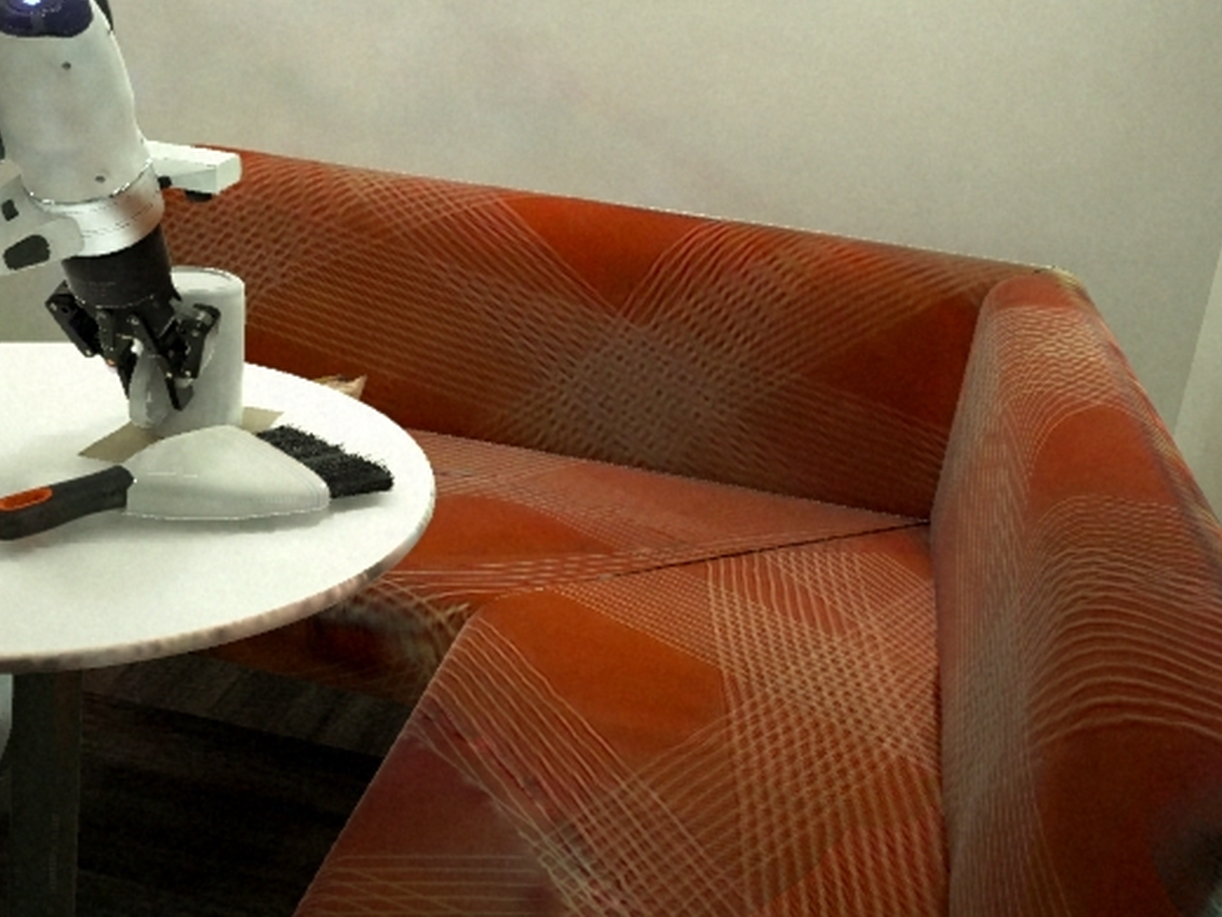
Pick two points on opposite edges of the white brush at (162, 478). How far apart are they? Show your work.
True size ≈ 25.2 cm
Edge pixels: (21, 492), (363, 459)
Size in pixels = √((363 − 21)² + (492 − 459)²) = 344 px
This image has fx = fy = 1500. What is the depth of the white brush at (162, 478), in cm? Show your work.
Distance = focal length × true size / size in pixels = 1500 × 25.2 / 344 = 109.9 cm
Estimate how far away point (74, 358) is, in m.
1.39
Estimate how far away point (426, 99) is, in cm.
228.2
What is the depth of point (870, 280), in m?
1.95
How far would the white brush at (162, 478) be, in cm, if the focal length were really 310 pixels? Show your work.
Distance = focal length × true size / size in pixels = 310 × 25.2 / 344 = 22.7 cm
